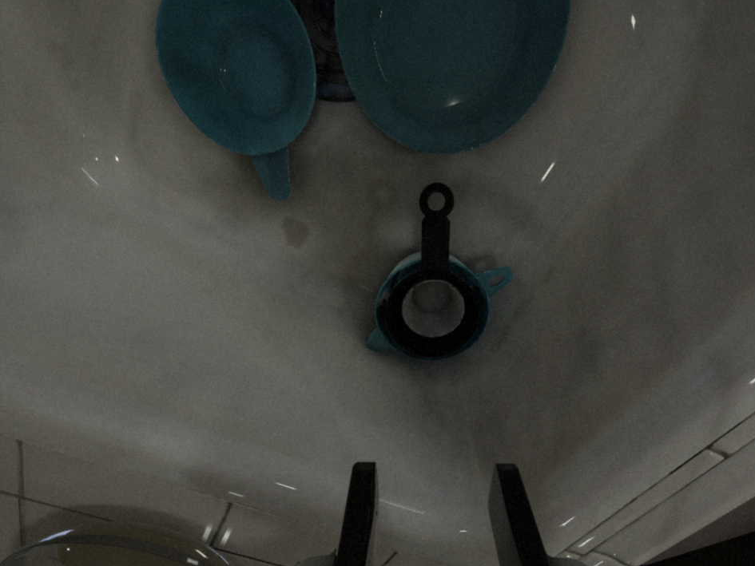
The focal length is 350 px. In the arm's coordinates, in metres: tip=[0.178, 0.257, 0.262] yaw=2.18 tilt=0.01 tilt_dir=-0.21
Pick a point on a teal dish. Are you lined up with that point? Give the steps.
Teal dish: at (413, 45)
Going straight down, the gripper lands at: (421, 273)
Error right in the picture ≈ -0.006 m
Error up in the picture ≈ 0.148 m
Picture right, in the arm's axes = (cos(yaw), sin(yaw)) = (cos(2.18), sin(2.18)) = (-0.572, 0.820)
Picture up, in the arm's axes = (-sin(yaw), cos(yaw)) = (-0.820, -0.572)
Move = error right × picture right + error up × picture up = -0.006 × (-0.572, 0.820) + 0.148 × (-0.820, -0.572) = (-0.118, -0.090) m
Goal = tip + move = (0.178, 0.257) + (-0.118, -0.090) = (0.060, 0.167) m
Length of the move = √((-0.118)² + (-0.090)²) = 0.148 m
Lined up (within 0.02 m)? 0.148 ≥ 0.02, so no
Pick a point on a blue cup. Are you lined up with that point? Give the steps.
Blue cup: at (203, 32)
Going straight down, the gripper lands at: (421, 273)
Error right in the picture ≈ -0.149 m
Error up in the picture ≈ 0.154 m
Picture right, in the arm's axes = (cos(yaw), sin(yaw)) = (cos(2.18), sin(2.18)) = (-0.572, 0.820)
Picture up, in the arm's axes = (-sin(yaw), cos(yaw)) = (-0.820, -0.572)
Move = error right × picture right + error up × picture up = -0.149 × (-0.572, 0.820) + 0.154 × (-0.820, -0.572) = (-0.041, -0.210) m
Goal = tip + move = (0.178, 0.257) + (-0.041, -0.210) = (0.137, 0.047) m
Length of the move = √((-0.041)² + (-0.210)²) = 0.214 m
Lined up (within 0.02 m)? 0.214 ≥ 0.02, so no
